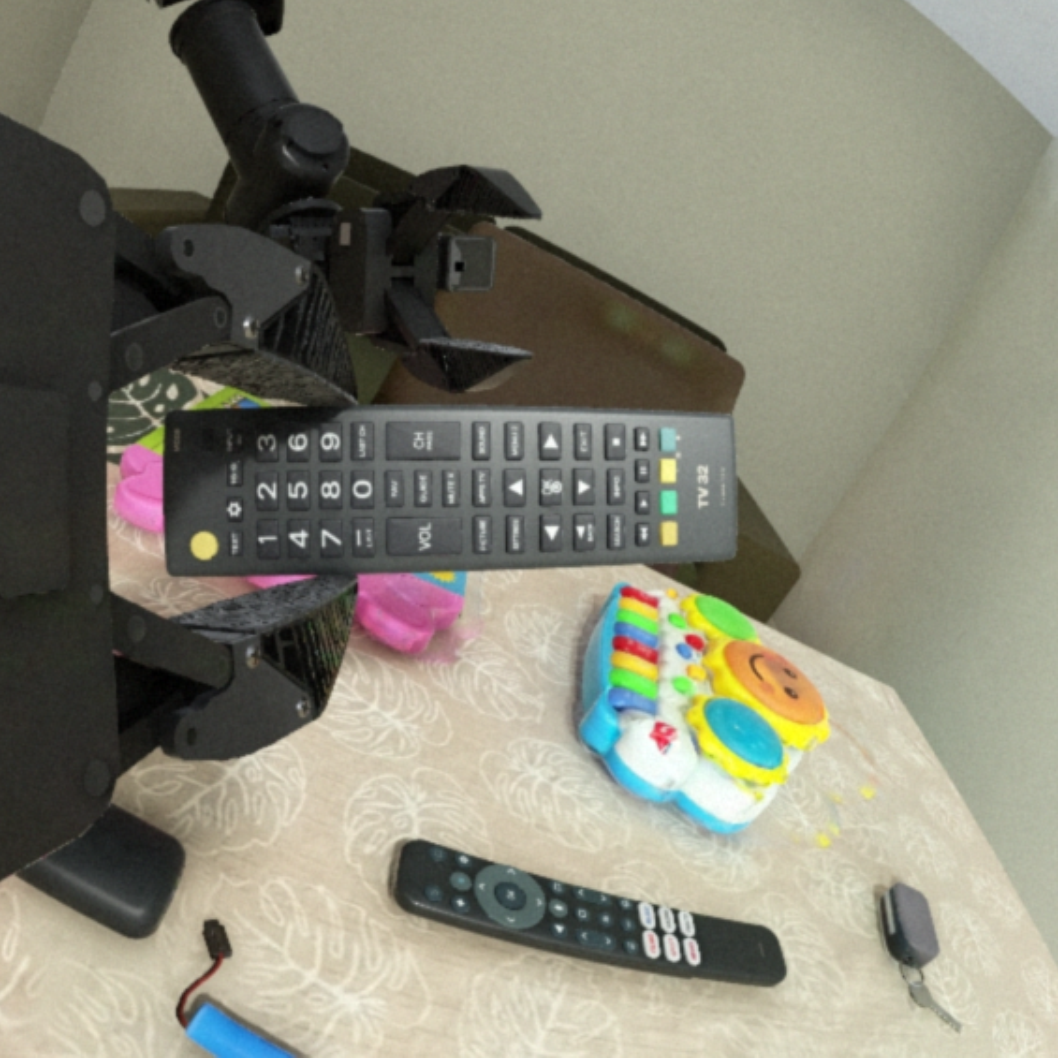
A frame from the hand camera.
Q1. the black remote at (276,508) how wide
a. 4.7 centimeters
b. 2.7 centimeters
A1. a

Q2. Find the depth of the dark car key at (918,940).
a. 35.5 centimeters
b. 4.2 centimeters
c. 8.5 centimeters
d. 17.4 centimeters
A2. a

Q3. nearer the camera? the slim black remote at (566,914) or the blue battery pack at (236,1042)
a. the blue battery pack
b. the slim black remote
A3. a

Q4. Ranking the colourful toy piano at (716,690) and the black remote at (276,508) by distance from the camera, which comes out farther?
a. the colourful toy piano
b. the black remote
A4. a

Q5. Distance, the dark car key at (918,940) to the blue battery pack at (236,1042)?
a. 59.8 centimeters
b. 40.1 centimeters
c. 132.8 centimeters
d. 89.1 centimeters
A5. b

